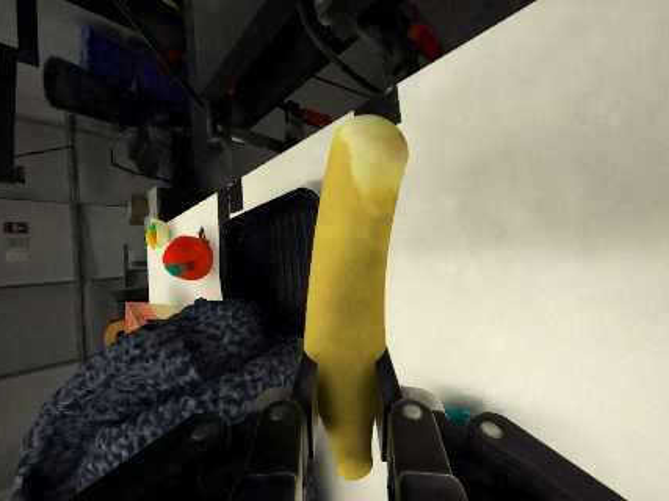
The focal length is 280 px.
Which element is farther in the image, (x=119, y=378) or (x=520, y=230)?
(x=119, y=378)

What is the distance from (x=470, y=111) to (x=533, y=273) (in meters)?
0.115

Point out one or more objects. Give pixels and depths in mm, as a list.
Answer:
- black cord [334,58]: 261 mm
- toy banana [347,370]: 98 mm
- red toy fruit [190,263]: 496 mm

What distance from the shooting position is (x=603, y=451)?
14.2cm

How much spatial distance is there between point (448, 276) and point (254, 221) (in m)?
0.259

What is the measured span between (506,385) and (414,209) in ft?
0.453

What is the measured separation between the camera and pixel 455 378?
0.655ft

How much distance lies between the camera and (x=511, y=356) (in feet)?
0.566

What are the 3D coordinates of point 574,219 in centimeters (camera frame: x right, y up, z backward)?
(13.4, 1.7, -14.9)

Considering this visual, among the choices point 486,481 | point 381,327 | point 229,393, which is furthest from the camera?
point 229,393

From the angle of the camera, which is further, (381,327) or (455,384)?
(455,384)

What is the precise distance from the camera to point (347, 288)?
0.110m

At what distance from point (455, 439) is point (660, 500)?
15.5cm

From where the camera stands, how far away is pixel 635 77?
0.428 ft

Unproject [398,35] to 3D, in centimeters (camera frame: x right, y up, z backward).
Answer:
(6.2, 20.2, -25.7)

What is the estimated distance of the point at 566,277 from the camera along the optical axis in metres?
0.152

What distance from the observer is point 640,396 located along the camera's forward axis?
13.1cm

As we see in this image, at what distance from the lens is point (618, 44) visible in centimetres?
13.5
